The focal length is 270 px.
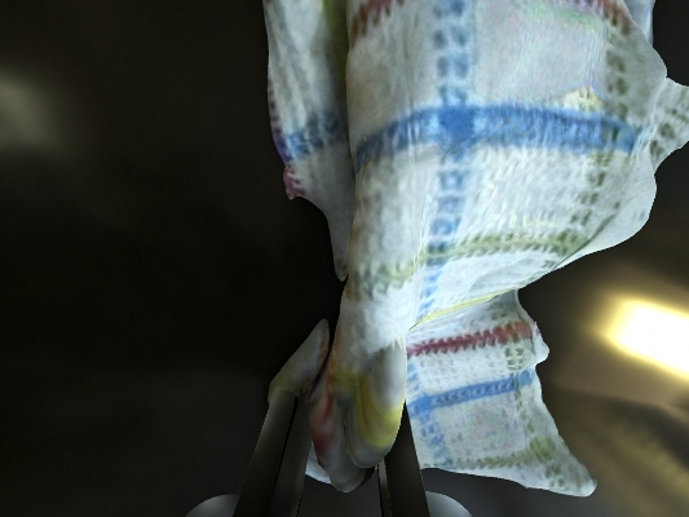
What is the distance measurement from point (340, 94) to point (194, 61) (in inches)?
1.53

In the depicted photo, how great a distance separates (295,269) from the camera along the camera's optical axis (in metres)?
0.094

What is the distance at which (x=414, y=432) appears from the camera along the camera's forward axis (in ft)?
0.380

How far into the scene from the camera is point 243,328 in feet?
0.320

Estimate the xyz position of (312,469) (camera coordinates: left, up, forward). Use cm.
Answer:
(1.0, -7.3, 9.6)

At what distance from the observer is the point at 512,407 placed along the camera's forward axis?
113 mm

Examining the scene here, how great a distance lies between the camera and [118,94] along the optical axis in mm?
75

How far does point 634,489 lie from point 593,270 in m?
0.180

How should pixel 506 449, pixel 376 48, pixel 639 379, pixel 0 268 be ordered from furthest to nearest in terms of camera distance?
1. pixel 639 379
2. pixel 506 449
3. pixel 0 268
4. pixel 376 48

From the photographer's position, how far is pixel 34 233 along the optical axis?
82 mm

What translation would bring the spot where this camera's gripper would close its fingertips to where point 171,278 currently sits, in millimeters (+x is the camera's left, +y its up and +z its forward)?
(55, 43, 6)

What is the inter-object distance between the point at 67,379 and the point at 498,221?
139mm

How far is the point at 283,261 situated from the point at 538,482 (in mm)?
135

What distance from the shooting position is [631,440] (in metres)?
0.153

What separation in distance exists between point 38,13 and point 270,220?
0.068 m

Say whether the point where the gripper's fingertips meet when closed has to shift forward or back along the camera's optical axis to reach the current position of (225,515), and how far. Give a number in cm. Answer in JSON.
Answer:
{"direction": "back", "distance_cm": 2.8}

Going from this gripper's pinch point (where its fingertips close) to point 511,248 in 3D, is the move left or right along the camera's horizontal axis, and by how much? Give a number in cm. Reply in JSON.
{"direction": "right", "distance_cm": 4.7}

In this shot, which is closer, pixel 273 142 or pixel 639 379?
pixel 273 142

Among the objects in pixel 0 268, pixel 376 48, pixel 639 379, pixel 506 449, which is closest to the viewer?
pixel 376 48

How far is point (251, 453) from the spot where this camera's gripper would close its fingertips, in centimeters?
5.6

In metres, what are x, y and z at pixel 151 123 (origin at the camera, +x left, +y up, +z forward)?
(0.051, 0.036, 0.078)

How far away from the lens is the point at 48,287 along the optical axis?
0.086m

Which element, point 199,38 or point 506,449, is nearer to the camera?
point 199,38

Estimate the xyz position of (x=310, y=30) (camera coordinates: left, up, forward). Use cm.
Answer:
(0.8, 5.9, 7.1)

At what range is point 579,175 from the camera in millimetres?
66

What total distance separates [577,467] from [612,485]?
116 mm
